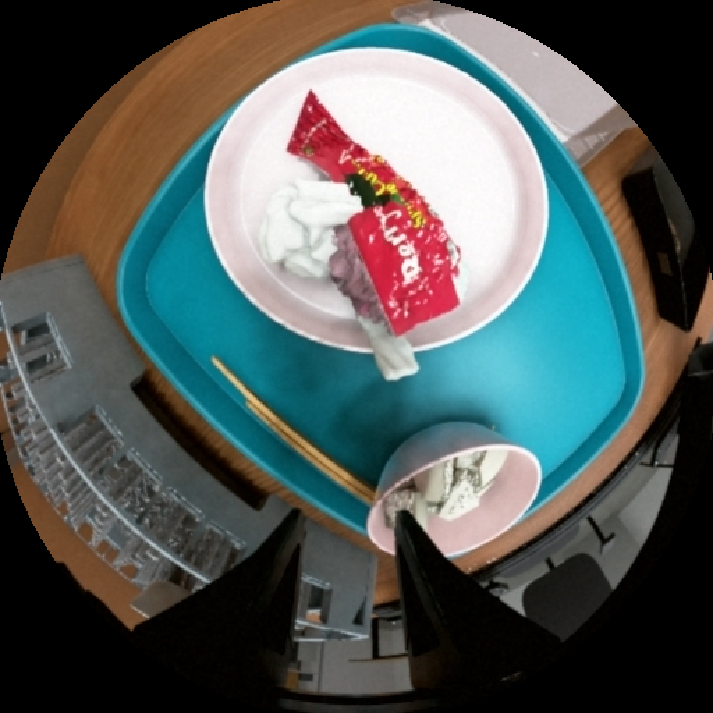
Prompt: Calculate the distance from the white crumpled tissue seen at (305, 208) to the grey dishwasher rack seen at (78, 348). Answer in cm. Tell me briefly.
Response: About 19.2cm, straight-line.

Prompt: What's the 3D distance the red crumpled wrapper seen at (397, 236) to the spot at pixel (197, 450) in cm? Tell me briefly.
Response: About 21.4cm, straight-line.

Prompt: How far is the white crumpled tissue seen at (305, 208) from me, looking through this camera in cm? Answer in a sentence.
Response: Its depth is about 8.2cm.

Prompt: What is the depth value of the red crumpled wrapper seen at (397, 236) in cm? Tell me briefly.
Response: Close to 8.3cm.

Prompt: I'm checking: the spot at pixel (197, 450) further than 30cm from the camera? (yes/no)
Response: No.

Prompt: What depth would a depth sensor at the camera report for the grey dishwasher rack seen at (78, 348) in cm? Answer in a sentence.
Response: Its depth is about 10.2cm.

